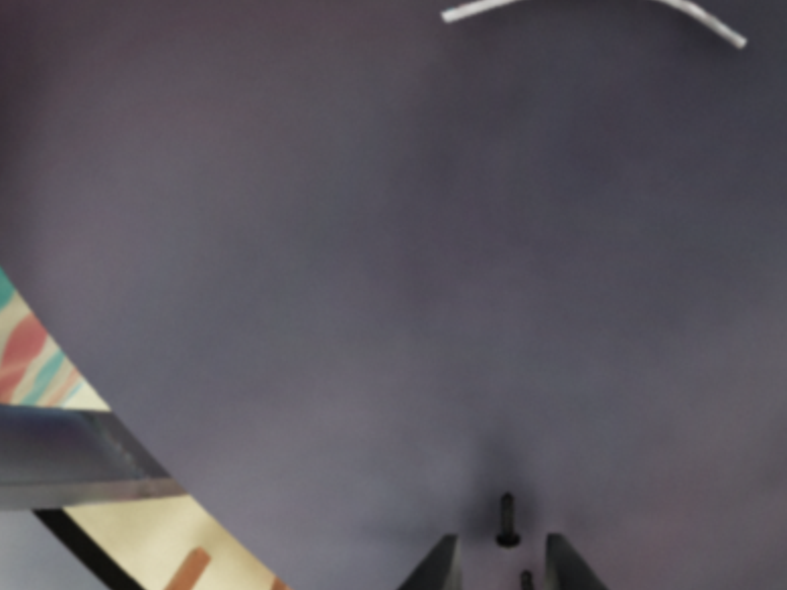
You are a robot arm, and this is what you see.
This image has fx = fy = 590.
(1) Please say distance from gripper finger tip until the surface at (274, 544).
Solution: Measured from the fingertips, the surface at (274, 544) is 51 millimeters away.
